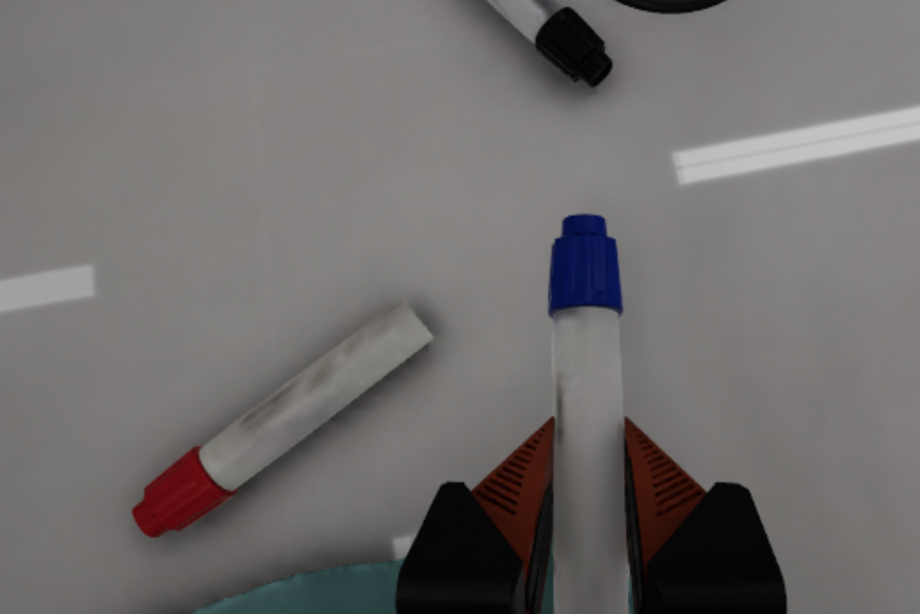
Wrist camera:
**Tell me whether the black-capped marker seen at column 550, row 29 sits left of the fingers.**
Yep

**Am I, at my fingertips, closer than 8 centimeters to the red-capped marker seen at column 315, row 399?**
Nope

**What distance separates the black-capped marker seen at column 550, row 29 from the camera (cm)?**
28.4

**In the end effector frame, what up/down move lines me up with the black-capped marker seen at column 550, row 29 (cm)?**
up 10.9

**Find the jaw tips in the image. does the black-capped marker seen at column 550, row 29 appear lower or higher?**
Higher

